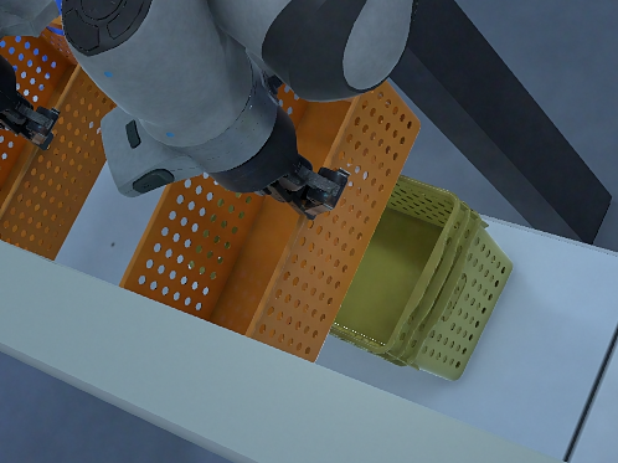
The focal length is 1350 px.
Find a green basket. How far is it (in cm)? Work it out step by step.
Location: (478, 329)
Edge pixels: (421, 369), (495, 242)
Apparent span = sqrt((495 - 421)^2 + (369 - 242)^2) = 147 px
Real span ≈ 14.6 cm
Depth = focal length * real span / apparent span = 1350 * 14.6 / 147 = 134.1 cm
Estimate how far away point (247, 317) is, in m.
1.265
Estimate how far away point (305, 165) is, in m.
1.024
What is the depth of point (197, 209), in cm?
124.6
